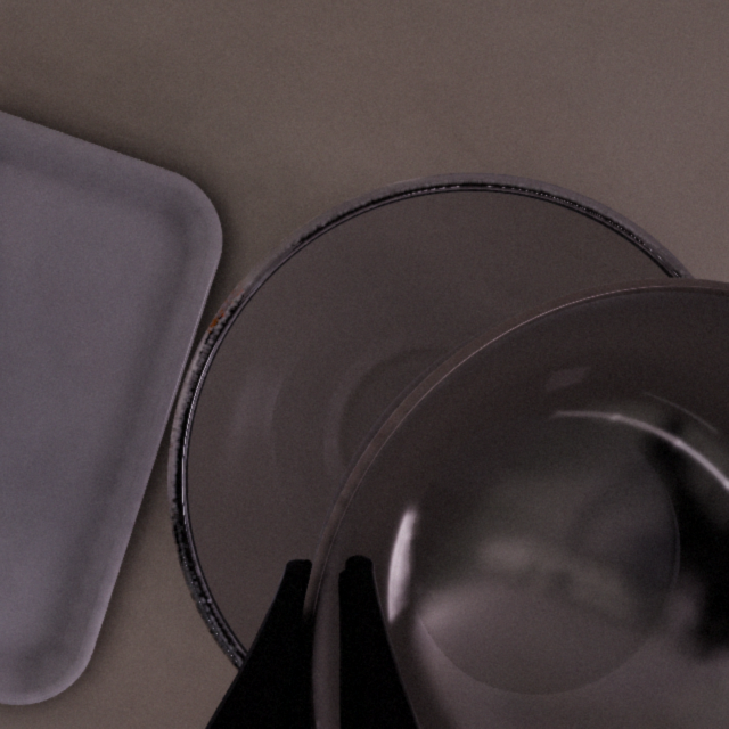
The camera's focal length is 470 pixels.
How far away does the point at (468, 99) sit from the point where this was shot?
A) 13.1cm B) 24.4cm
B
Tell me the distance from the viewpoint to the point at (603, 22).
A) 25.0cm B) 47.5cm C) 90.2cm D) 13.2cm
A
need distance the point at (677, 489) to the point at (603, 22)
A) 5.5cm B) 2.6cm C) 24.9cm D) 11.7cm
C
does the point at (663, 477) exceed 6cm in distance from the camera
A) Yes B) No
A
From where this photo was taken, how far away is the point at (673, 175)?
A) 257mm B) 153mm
A
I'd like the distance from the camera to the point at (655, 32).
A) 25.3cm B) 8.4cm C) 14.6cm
A
